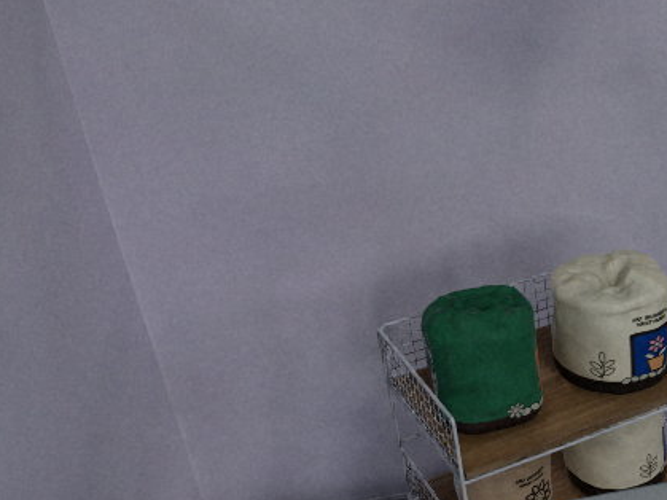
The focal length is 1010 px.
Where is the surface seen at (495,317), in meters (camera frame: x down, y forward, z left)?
(0.067, 1.004, -0.161)

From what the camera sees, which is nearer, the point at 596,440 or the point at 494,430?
the point at 494,430

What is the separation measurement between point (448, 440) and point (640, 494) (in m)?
0.81

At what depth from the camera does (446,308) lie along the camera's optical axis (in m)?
1.04

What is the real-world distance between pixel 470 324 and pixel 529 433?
0.440ft

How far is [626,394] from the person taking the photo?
1.06 metres

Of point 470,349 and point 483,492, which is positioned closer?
point 470,349

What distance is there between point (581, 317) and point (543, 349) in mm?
137

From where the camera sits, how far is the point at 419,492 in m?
1.22

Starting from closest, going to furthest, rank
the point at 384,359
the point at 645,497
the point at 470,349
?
the point at 645,497, the point at 470,349, the point at 384,359

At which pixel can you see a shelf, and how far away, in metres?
(570, 421), 1.036 metres

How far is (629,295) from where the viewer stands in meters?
1.02

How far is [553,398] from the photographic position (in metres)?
1.07

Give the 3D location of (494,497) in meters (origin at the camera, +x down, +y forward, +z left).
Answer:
(0.262, 1.072, -0.170)

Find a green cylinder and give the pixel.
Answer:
(481, 376)

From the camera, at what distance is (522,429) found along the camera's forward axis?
1037mm

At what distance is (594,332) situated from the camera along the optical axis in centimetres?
102.8

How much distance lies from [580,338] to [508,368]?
9.0 centimetres

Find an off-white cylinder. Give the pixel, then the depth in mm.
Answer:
(604,301), 1016 mm

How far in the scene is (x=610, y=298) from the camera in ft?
3.35
